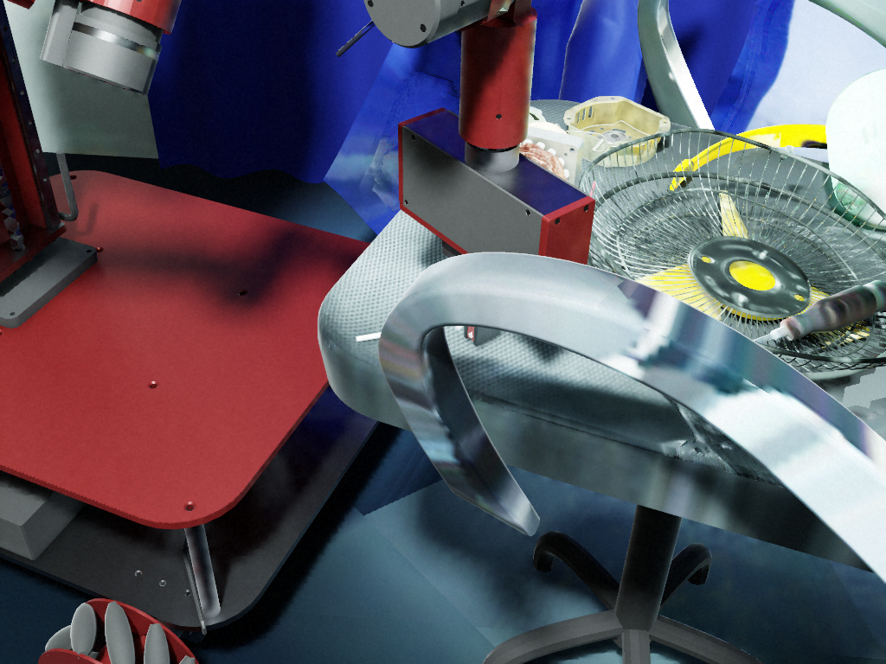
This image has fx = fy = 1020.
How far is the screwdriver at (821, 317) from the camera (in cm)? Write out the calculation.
Actual size ≈ 2.5 cm
Endpoints: (815, 301), (827, 332)
Size in pixels = √((827 - 815)² + (332 - 301)²) = 33 px
Distance = focal length · actual size / size in pixels = 1020 · 2.5 / 33 = 77.3 cm
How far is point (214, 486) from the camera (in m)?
1.077
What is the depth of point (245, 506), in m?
1.290
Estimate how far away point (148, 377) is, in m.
1.205
